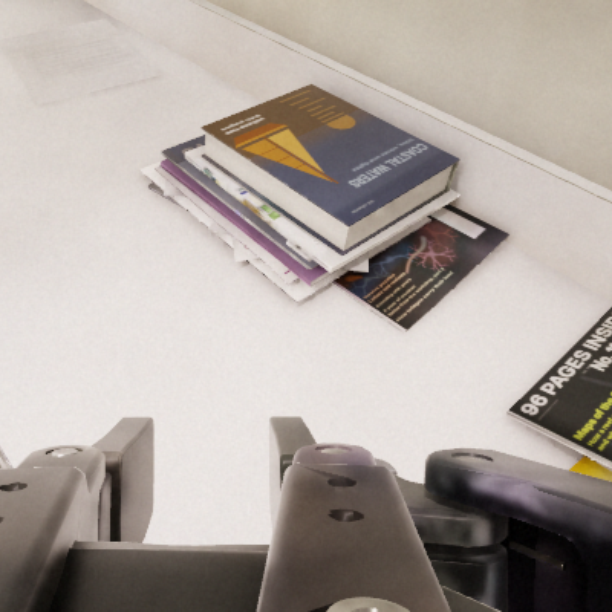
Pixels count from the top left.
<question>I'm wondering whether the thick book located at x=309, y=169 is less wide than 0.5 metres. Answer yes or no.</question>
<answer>yes</answer>
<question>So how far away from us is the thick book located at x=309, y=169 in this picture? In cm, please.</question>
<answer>66.0 centimetres</answer>
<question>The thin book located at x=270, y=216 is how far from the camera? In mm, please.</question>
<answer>665 millimetres</answer>
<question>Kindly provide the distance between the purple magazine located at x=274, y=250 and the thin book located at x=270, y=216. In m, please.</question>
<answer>0.043 metres</answer>
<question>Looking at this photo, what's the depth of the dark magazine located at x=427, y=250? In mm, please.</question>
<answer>680 millimetres</answer>
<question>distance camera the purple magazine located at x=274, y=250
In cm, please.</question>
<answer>64.8 centimetres</answer>
